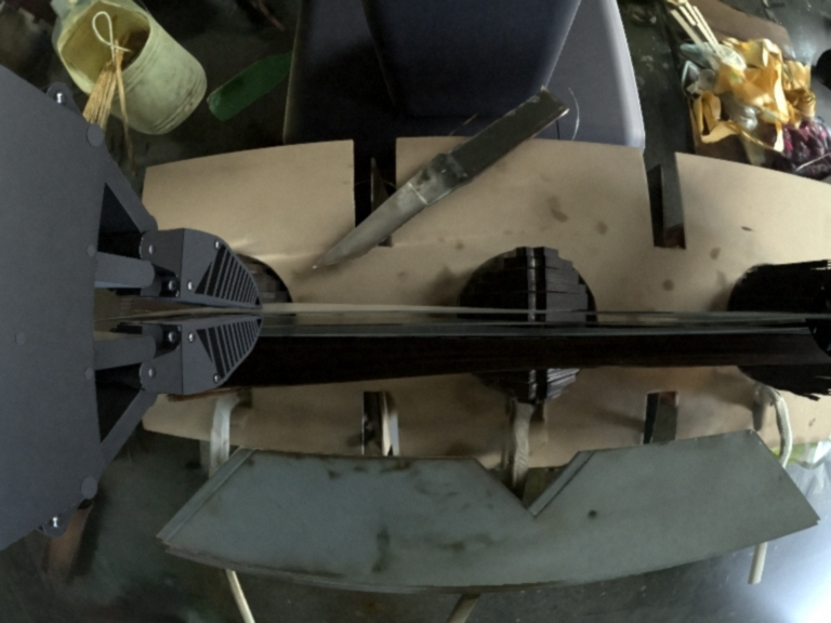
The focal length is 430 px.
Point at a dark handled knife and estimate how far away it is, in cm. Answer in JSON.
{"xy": [517, 132], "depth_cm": 25.3}
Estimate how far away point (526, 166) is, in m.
0.260
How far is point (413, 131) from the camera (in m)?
0.463
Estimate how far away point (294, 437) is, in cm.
28.4
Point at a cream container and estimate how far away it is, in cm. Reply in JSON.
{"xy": [135, 90], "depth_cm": 58.6}
